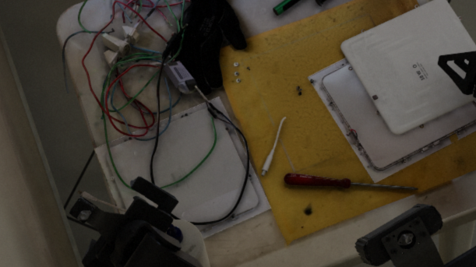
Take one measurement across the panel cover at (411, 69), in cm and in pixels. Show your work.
True span ≈ 19.5 cm
Edge pixels: (366, 91), (473, 41)
Apparent span = sqrt((473 - 366)^2 + (91 - 41)^2) = 118 px
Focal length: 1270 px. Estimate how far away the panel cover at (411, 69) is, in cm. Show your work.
Distance = focal length * true span / apparent span = 1270 * 19.5 / 118 = 209.9 cm
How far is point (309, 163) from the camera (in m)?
2.027
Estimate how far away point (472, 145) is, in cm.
200.8
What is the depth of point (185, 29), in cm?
212.7
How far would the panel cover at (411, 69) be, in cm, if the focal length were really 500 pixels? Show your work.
Distance = focal length * true span / apparent span = 500 * 19.5 / 118 = 82.6 cm
